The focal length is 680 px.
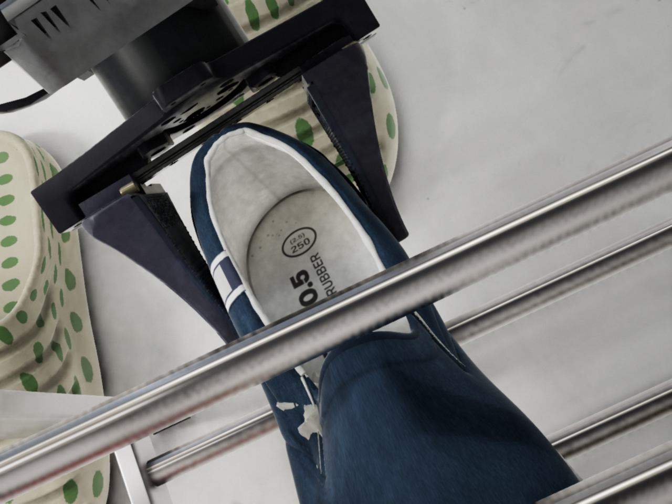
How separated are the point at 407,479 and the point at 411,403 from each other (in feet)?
0.062

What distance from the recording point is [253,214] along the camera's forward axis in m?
0.302

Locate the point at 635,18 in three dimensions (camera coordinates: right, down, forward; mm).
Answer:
(174, -135, 397)

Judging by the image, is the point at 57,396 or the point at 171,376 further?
the point at 57,396

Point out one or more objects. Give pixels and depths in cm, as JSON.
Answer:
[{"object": "silver metal shoe rack", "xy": [52, 421], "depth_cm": 24.9}]

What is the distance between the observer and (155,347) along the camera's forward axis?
1.274 feet

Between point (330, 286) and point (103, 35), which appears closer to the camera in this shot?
point (103, 35)

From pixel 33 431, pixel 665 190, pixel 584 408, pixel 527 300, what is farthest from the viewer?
pixel 584 408

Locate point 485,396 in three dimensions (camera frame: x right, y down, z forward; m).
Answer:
(0.043, 0.041, 0.194)

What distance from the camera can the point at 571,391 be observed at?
0.350 m

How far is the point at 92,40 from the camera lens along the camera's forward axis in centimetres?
18.5

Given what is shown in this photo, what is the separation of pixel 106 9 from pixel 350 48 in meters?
0.089

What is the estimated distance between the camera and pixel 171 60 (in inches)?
9.31

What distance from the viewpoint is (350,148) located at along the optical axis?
254 mm

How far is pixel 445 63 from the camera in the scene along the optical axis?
40.7cm

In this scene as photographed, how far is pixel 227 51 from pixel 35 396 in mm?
139

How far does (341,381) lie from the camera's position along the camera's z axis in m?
0.186

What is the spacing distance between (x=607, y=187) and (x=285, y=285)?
15.7 cm
